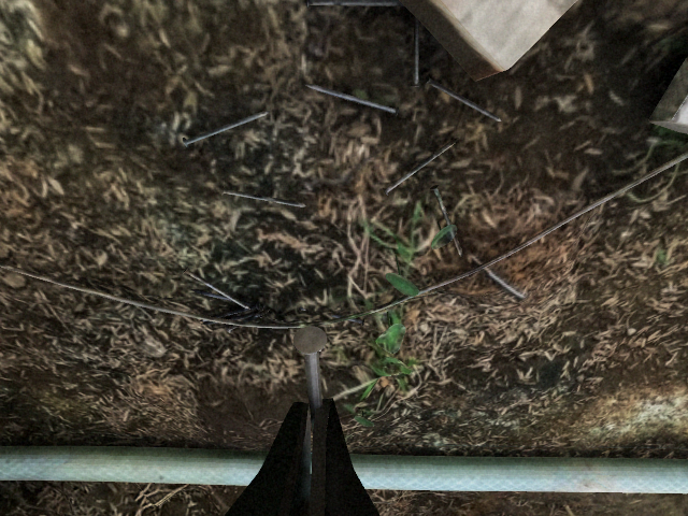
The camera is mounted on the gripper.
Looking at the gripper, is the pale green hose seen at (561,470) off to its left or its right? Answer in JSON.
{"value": "right"}
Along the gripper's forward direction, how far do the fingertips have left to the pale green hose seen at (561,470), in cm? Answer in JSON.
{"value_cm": 15.3}
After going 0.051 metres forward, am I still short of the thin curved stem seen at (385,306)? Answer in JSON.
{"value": true}
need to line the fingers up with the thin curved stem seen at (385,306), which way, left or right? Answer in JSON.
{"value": "right"}
